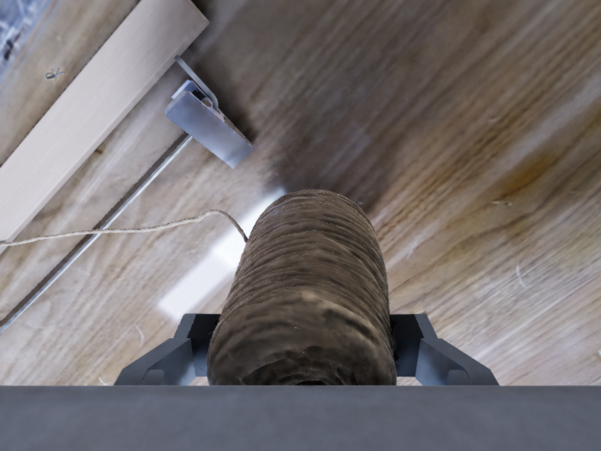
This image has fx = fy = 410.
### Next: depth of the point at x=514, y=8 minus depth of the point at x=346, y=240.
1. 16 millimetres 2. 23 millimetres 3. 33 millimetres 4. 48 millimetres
4. 48 millimetres

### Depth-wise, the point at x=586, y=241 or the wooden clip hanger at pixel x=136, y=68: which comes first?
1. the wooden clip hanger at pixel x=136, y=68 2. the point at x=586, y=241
1. the wooden clip hanger at pixel x=136, y=68

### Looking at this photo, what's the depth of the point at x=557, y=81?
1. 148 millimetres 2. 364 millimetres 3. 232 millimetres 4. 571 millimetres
3. 232 millimetres

